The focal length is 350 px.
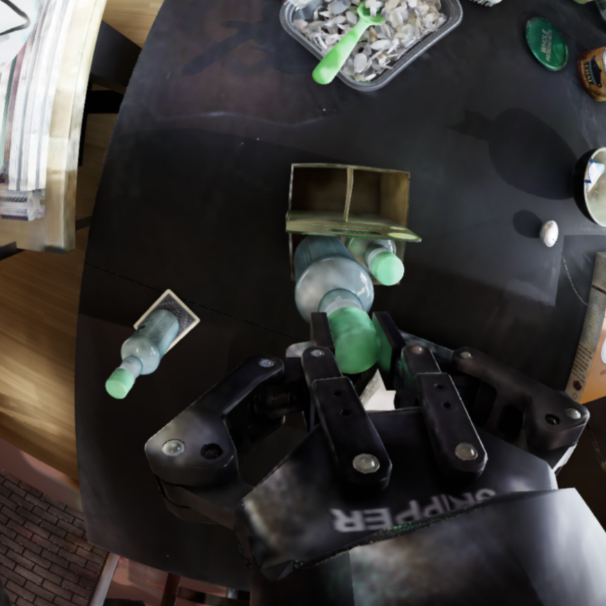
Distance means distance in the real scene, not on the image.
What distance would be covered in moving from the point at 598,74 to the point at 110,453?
1.062 m

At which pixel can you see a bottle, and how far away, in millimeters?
(332, 280), 201 millimeters

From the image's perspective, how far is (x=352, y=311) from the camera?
16.3 cm

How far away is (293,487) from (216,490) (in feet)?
0.066

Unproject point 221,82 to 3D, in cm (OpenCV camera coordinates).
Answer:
(-9.8, -26.6, 35.4)

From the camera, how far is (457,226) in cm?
42.9

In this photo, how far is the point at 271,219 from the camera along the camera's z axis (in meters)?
0.420

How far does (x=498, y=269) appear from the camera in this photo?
452 millimetres

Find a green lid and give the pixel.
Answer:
(542, 45)

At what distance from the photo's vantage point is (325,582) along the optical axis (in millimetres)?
37

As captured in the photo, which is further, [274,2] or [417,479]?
[274,2]

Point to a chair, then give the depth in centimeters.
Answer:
(226, 602), 94.6 centimeters

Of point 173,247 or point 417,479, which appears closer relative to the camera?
point 417,479

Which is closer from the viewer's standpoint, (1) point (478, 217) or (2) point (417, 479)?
(2) point (417, 479)

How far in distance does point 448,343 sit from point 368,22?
1.461ft

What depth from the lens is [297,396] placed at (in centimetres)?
12.5

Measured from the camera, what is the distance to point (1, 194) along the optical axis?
306 millimetres

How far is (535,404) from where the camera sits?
9.0cm

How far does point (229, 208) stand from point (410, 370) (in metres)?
0.355

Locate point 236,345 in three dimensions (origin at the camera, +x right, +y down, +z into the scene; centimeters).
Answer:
(-9.4, 6.1, 48.4)
